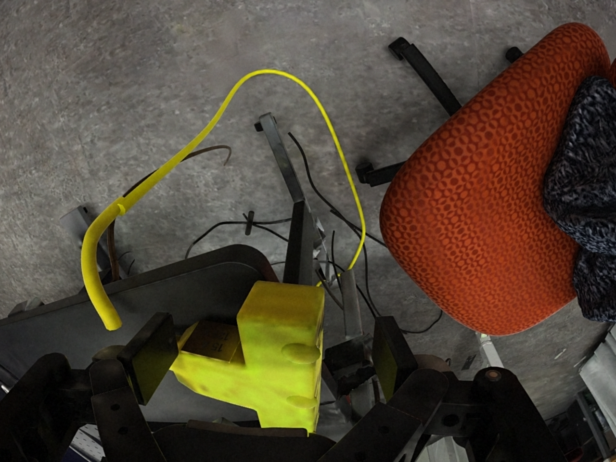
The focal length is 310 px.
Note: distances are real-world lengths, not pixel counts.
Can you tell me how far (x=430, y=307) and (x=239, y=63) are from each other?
111.5cm

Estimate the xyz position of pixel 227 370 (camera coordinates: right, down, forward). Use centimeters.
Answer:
(-3.8, 6.6, 13.5)

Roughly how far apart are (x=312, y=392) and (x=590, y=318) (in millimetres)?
562

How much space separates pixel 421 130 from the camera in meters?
0.833

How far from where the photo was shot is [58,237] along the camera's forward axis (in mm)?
1061

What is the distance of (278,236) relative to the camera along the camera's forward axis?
1019mm

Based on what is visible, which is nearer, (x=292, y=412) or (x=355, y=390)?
(x=292, y=412)

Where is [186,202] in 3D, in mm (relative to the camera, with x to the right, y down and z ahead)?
(-396, -94, 969)

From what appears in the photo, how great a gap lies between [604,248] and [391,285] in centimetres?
86.7

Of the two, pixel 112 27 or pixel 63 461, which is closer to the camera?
pixel 63 461

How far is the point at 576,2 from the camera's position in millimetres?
549

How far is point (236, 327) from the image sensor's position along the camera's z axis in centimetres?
15.4

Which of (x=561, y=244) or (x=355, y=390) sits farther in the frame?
(x=561, y=244)

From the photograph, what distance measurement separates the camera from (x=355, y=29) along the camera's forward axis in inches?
27.50

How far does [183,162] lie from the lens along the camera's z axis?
900mm

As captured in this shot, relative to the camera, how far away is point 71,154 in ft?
2.871

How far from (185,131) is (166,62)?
0.715 ft
